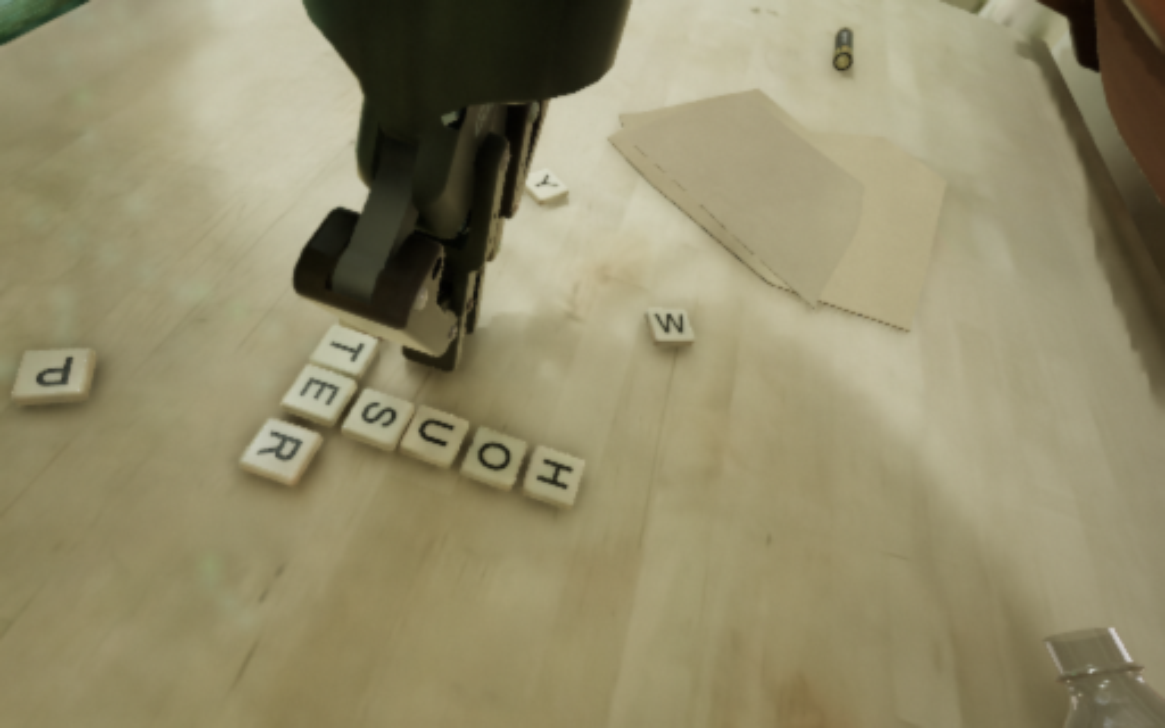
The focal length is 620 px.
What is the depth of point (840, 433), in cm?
27.2
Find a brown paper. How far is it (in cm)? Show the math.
Pixel: (795, 224)
Edge pixels: (614, 133), (930, 254)
Span in the image = √((930 - 614)² + (254 - 133)²) = 338 px
Real span ≈ 19.7 cm
Depth = focal length × real span / span in the image = 620 × 19.7 / 338 = 36.1 cm
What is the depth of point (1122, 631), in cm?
24.5
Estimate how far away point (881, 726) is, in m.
0.203
